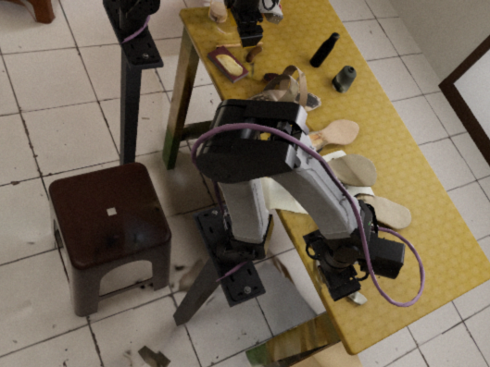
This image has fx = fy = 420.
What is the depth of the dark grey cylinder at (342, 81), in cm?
110.1
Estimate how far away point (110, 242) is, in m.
1.112
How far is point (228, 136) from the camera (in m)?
0.506
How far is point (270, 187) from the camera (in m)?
0.977
